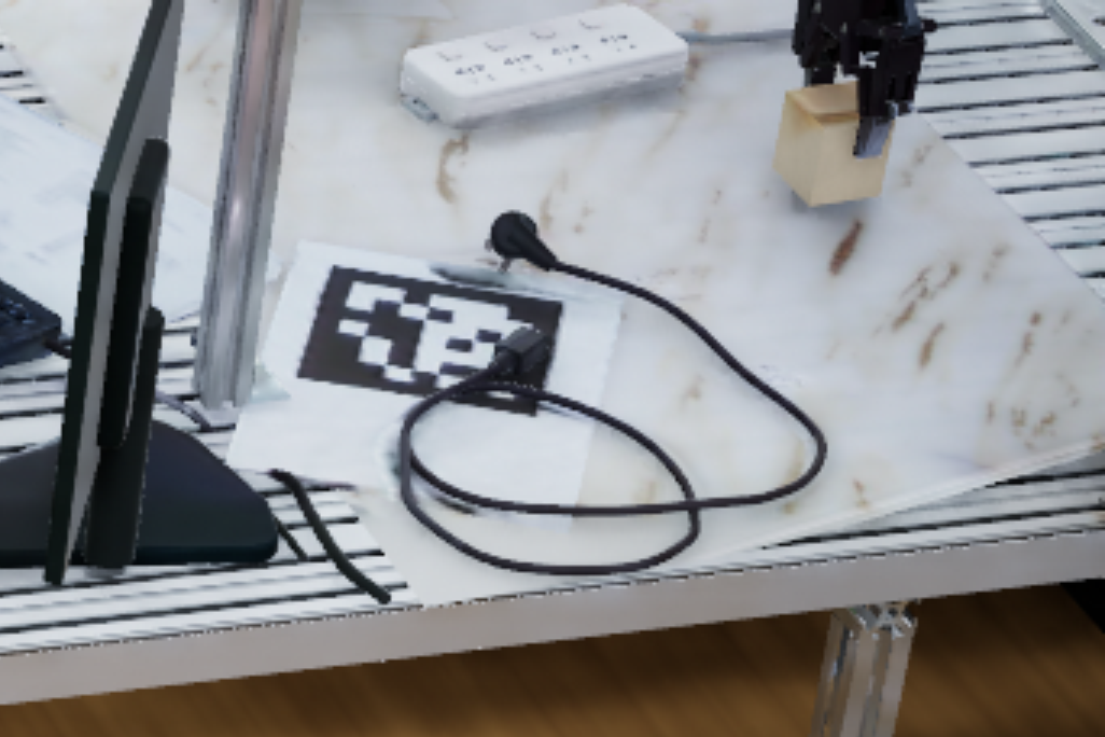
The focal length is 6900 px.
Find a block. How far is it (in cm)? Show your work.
Position in the image: (828, 114)
Edges: (822, 203), (845, 81)
Size in the image = sqrt((845 - 822)^2 + (203 - 81)^2) = 124 px
Physical size: about 9.0 cm
Distance = focal length * physical size / size in the image = 6900 * 9.0 / 124 = 500.8 cm
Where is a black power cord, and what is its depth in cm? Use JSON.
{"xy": [508, 237], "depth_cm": 456.3}
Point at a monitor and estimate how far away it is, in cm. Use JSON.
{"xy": [121, 480], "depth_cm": 416.9}
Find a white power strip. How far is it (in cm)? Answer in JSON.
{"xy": [573, 75], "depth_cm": 479.7}
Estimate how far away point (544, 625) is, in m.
4.276
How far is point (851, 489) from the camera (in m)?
4.402
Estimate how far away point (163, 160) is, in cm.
409.0
